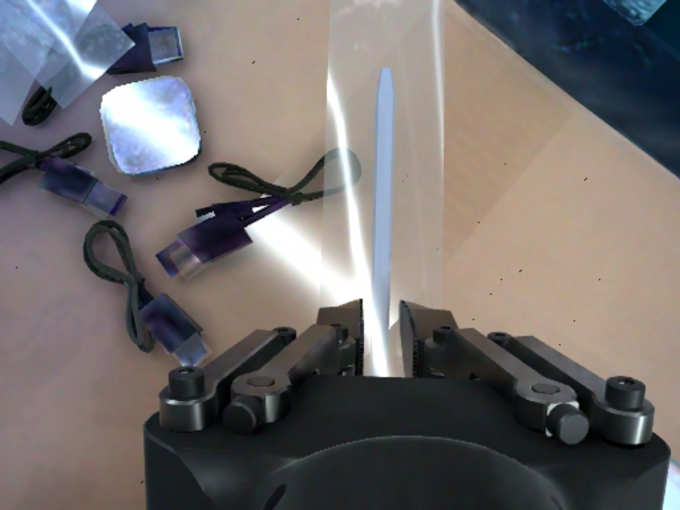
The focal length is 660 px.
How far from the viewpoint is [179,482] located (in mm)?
109

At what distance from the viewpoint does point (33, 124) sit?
29.2 cm

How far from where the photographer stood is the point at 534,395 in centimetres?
11.8

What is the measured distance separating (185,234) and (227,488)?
18.9 cm

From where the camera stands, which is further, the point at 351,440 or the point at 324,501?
the point at 351,440

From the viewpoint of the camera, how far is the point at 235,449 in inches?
4.32

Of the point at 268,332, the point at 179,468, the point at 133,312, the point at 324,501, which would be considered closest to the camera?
the point at 324,501

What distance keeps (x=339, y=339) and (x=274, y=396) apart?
4.6 centimetres

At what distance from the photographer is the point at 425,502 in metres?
0.075

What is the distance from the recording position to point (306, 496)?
0.276ft

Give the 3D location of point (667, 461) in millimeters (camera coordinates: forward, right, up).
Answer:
(112, 55, -35)

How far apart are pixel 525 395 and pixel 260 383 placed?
0.048 metres

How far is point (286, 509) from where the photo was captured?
8.5 centimetres

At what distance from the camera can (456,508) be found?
0.243 feet

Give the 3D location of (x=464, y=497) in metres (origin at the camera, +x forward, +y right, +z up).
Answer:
(0.076, 0.014, -0.028)

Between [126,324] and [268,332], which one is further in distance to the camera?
[126,324]
